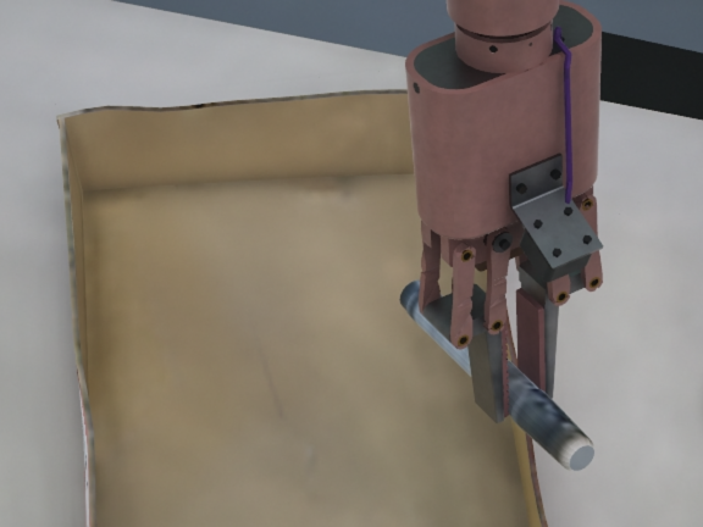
Query: Looking at this photo, what's the depth of the spot at pixel (380,410) (metres)? Round it.
Result: About 1.4 m.
Query: Along the viewing direction, how far away is the spot at pixel (333,476) (metres)? Round it.
Result: About 1.4 m.
Query: Need the farther of the spot at pixel (487,461) and the spot at pixel (573,17) from the camera.
Result: The spot at pixel (487,461).
Query: Distance of the spot at pixel (372,482) from the lens (metres)? Round it.
Result: About 1.4 m.
Query: distance camera the spot at pixel (555,420)
(Unit: metres) Round it.
Result: About 1.2 m.
Query: Depth of the spot at pixel (71,195) from the viewer (metres)? Round it.
Result: About 1.4 m.
